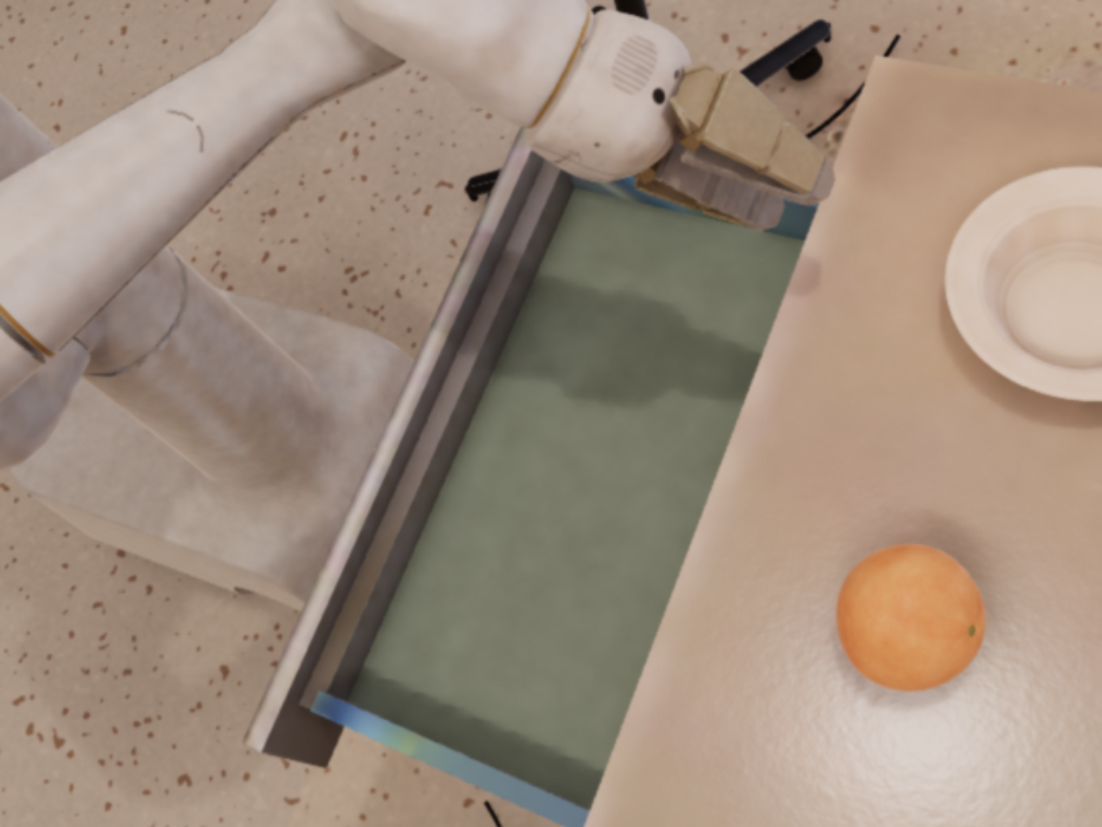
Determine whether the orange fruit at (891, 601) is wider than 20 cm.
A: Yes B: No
B
